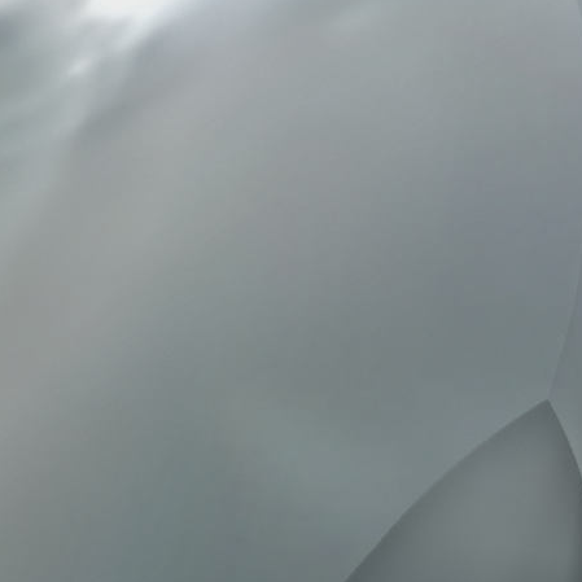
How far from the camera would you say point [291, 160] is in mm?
54mm

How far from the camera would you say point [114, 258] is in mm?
65mm

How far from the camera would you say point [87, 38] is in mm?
125mm

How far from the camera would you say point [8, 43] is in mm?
135mm

